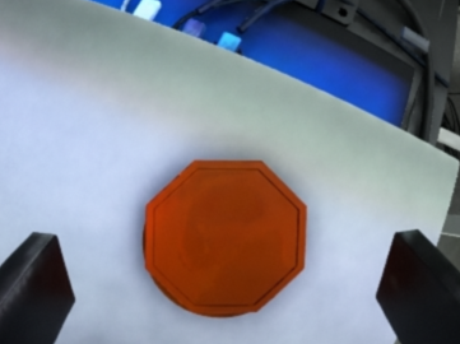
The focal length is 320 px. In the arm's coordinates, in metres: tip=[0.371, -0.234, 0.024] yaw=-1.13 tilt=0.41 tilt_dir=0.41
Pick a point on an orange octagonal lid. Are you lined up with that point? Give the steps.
Orange octagonal lid: pixel (238, 245)
Where the gripper would land: (221, 228)
Error right in the image ≈ 0.007 m
Error up in the image ≈ -0.007 m
Image right, in the arm's axes = (cos(yaw), sin(yaw)) = (cos(-1.13), sin(-1.13)) = (0.427, -0.904)
Image up, in the arm's axes = (-sin(yaw), cos(yaw)) = (0.904, 0.427)
Move = error right × image right + error up × image up = 0.007 × (0.427, -0.904) + (-0.007) × (0.904, 0.427) = (-0.003, -0.009) m
Goal = tip + move = (0.371, -0.234) + (-0.003, -0.009) = (0.368, -0.243) m
Distance to move = √((-0.003)² + (-0.009)²) = 0.009 m
Lined up (within 0.02 m)? 0.009 < 0.02, so yes
